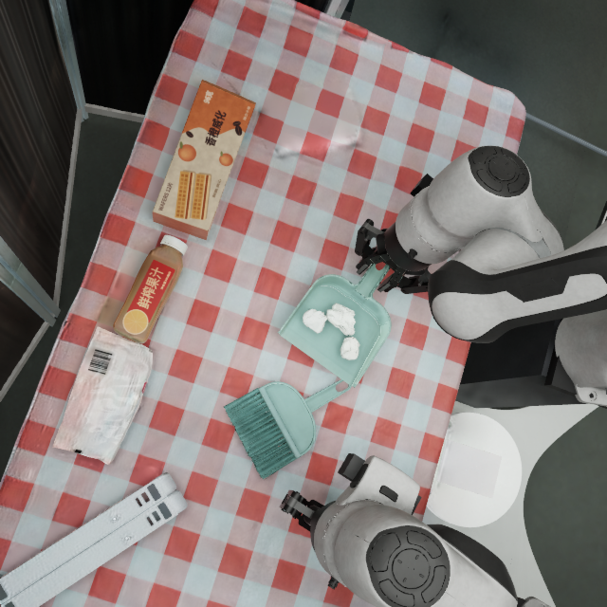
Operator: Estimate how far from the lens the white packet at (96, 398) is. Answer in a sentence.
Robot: The estimated depth of the white packet at (96, 398) from the camera is 1011 millimeters.
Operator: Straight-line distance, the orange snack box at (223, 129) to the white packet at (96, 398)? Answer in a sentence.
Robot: Taking depth into account, the orange snack box at (223, 129) and the white packet at (96, 398) are 437 millimeters apart.
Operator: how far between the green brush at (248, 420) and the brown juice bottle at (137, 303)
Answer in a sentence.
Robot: Going straight from the green brush at (248, 420) to the brown juice bottle at (137, 303) covers 237 millimeters.
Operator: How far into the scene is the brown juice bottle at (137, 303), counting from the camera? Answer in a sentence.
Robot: The estimated depth of the brown juice bottle at (137, 303) from the camera is 1021 millimeters.
